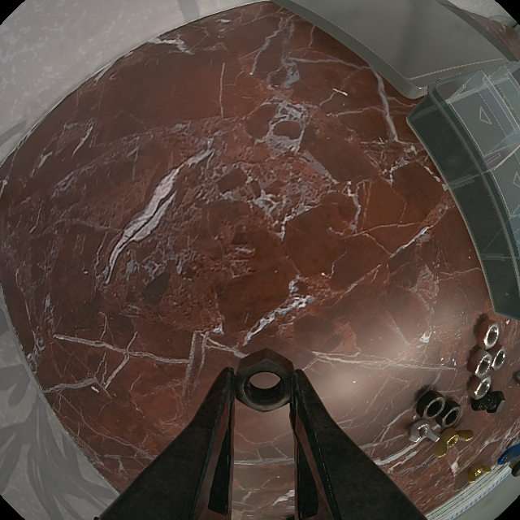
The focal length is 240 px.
does the gripper need to shift right to line up with the silver nut at 496,363 -> yep
Side of the black metal hardware at 437,399 with respect to the end effector: left or right? -> right
in gripper-cam coordinates, is the silver nut at 496,363 an up move or a down move? -> down
Along the approach axis only, how far from the fingertips to the black metal hardware at 437,399? Use centimeters. -> 1.2 cm
What distance along the pointing axis separates the jaws from the silver nut at 496,363? Use centimeters. -> 2.1 cm
Report the black metal hardware at 437,399's offset above or below the gripper's aim line in the gripper frame. Use centimeters. -> down by 7.5 cm
